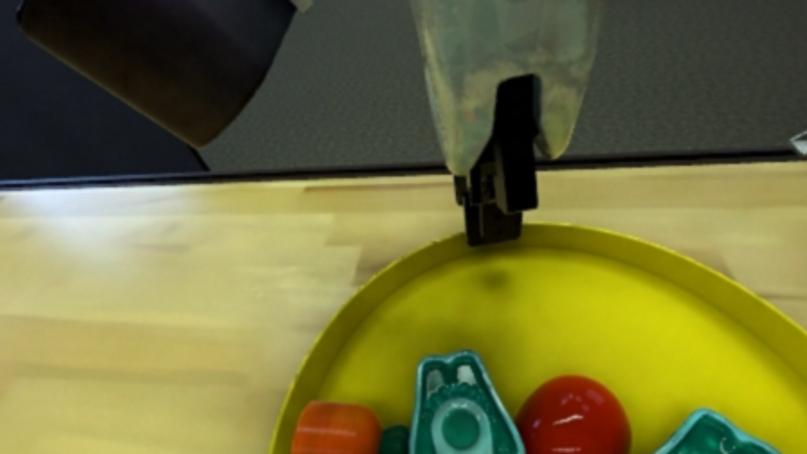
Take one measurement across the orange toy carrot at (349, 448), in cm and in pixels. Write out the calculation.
Physical size ≈ 4.7 cm
Endpoints: (291, 448), (408, 448)
Size in the image = 408 - 291 = 117 px
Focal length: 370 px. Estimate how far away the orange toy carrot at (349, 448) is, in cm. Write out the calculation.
Distance = focal length * physical size / size in the image = 370 * 4.7 / 117 = 14.9 cm
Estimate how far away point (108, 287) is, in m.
0.286
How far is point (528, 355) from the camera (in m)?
0.196
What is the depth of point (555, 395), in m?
0.162
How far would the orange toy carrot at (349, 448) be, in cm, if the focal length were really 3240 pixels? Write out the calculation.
Distance = focal length * physical size / size in the image = 3240 * 4.7 / 117 = 130.2 cm
